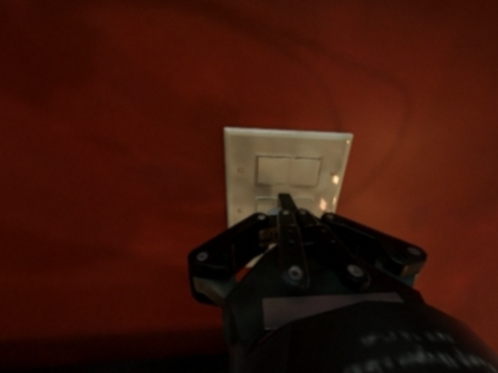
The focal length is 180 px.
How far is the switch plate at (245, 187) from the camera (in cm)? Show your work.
Actual size ~ 12.1 cm
Edge pixels: (225, 177), (342, 177)
Apparent size = 342 - 225 = 117 px
Distance from the camera = focal length * actual size / apparent size = 180 * 12.1 / 117 = 18.6 cm
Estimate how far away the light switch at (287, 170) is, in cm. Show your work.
Actual size ~ 5.9 cm
Edge pixels: (258, 169), (317, 172)
Apparent size = sqrt((317 - 258)**2 + (172 - 169)**2) = 59 px
Distance from the camera = focal length * actual size / apparent size = 180 * 5.9 / 59 = 18.0 cm
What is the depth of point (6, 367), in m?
0.279
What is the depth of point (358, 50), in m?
0.148
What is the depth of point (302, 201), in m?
0.192
